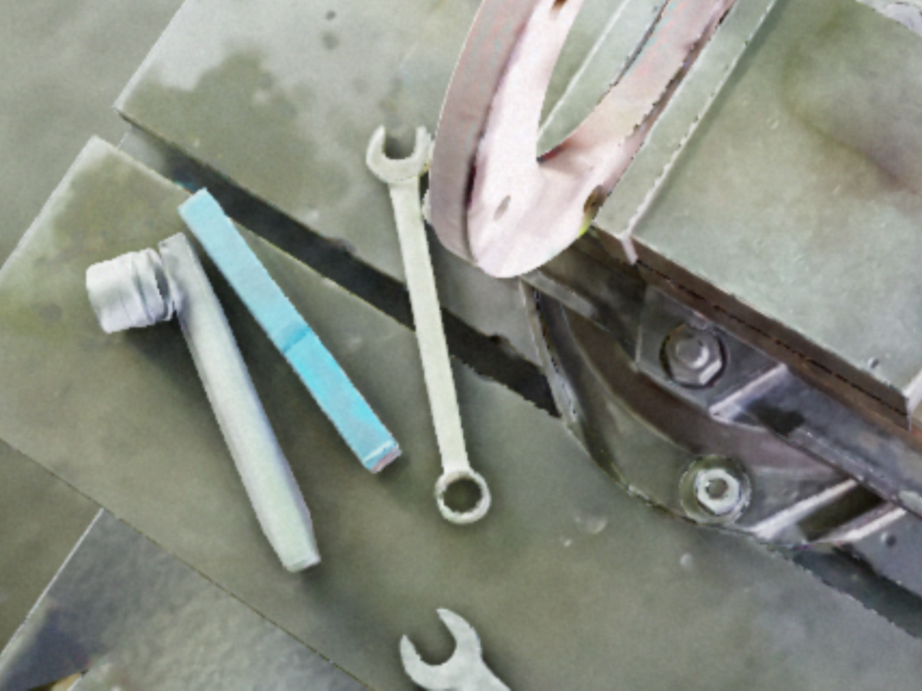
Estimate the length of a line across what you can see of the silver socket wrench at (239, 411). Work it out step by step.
True size ≈ 19.4 cm
Edge pixels: (168, 239), (305, 568)
Apparent size = sqrt((305 - 168)^2 + (568 - 239)^2) = 356 px
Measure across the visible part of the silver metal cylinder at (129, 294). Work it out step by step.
True size ≈ 3.9 cm
Edge pixels: (120, 256), (138, 326)
Apparent size = sqrt((138 - 120)^2 + (326 - 256)^2) = 72 px
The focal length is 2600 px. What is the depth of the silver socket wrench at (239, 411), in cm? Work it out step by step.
Depth = focal length * true size / apparent size = 2600 * 19.4 / 356 = 141.7 cm
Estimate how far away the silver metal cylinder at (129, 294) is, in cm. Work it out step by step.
Depth = focal length * true size / apparent size = 2600 * 3.9 / 72 = 140.8 cm
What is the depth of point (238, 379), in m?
1.360
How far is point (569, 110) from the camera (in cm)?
122.5
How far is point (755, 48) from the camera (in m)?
1.218
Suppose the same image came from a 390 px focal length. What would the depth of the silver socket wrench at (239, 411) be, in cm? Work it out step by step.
Depth = focal length * true size / apparent size = 390 * 19.4 / 356 = 21.3 cm
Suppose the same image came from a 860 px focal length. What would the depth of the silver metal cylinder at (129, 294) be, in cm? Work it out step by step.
Depth = focal length * true size / apparent size = 860 * 3.9 / 72 = 46.6 cm
